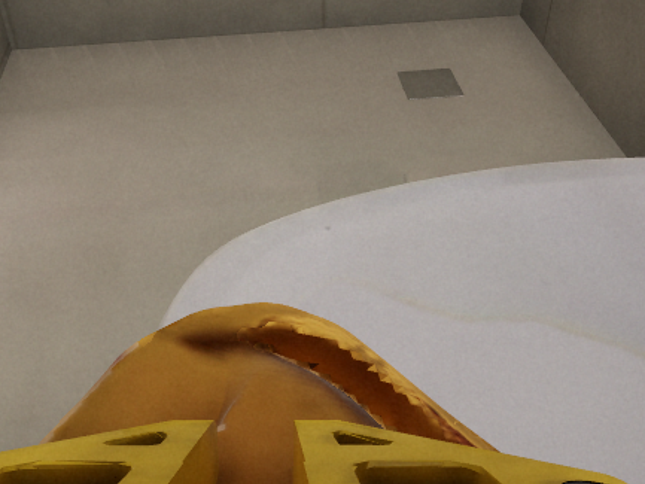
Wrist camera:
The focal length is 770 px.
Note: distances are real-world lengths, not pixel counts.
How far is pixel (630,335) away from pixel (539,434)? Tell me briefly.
7.4 cm or so.
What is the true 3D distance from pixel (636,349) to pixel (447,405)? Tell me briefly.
Estimated: 9.3 cm.
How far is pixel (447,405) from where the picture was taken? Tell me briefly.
Looks like 32.5 cm.
